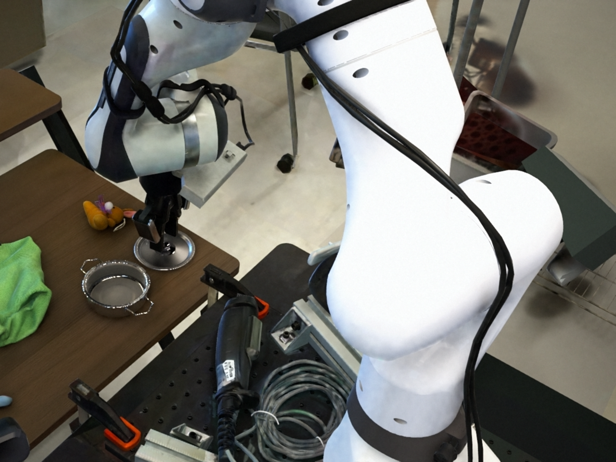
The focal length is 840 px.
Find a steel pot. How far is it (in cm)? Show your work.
Pixel: (119, 298)
Edge pixels: (83, 289), (150, 284)
Apparent size = √((150 − 83)² + (289 − 284)²) = 67 px
Real size ≈ 9.8 cm
Distance from the camera = focal length × real size / apparent size = 840 × 9.8 / 67 = 122.9 cm
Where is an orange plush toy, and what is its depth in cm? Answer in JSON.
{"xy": [99, 215], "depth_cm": 135.8}
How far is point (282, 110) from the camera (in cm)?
296.0
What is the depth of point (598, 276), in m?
2.508
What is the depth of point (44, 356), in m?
1.190
